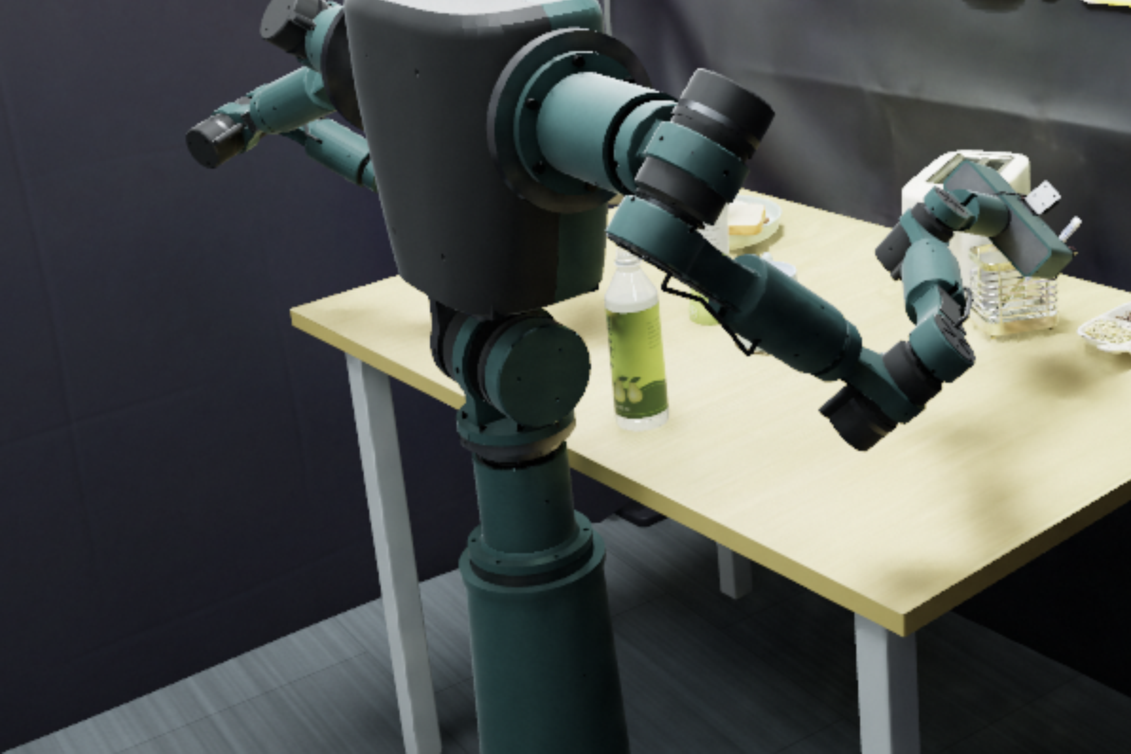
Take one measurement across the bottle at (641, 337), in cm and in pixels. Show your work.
True size ≈ 6.2 cm
Edges: (608, 341), (662, 336)
Apparent size = √((662 − 608)² + (341 − 336)²) = 54 px
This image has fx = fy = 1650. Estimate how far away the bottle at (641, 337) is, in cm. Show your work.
Depth = focal length × true size ÷ apparent size = 1650 × 6.2 ÷ 54 = 189.4 cm
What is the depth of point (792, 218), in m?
2.603
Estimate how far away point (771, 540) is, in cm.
164.0
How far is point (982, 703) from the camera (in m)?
2.611
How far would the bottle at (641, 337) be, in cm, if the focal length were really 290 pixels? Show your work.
Depth = focal length × true size ÷ apparent size = 290 × 6.2 ÷ 54 = 33.3 cm
